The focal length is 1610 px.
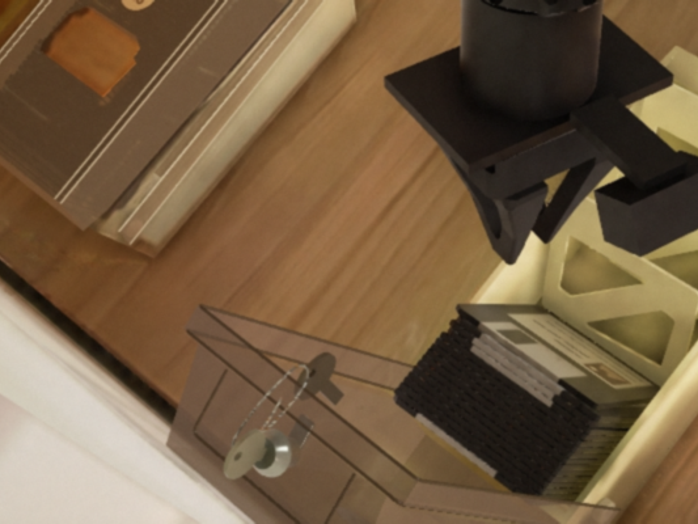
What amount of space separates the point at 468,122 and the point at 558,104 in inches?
1.46

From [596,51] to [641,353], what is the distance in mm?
258

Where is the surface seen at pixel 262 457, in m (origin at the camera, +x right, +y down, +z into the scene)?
(-0.034, 0.076, 0.624)

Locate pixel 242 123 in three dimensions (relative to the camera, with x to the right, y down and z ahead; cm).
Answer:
(-6.5, -8.4, 98.0)

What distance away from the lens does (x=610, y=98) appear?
0.637 m

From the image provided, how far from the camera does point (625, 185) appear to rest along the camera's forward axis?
61.5cm

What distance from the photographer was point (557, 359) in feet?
2.633

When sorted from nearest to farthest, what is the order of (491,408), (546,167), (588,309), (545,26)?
(545,26), (546,167), (491,408), (588,309)

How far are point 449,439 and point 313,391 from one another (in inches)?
6.21

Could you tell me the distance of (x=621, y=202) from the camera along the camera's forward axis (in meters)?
0.603

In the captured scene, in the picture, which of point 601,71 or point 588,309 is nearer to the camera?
point 601,71

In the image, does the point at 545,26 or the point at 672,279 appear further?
the point at 672,279

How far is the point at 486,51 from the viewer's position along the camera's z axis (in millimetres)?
637

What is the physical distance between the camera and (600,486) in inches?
30.76

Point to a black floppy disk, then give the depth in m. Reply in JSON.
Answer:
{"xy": [536, 339], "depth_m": 0.818}

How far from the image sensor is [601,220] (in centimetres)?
62.2

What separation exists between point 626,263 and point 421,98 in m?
0.200

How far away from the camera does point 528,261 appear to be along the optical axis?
2.803ft
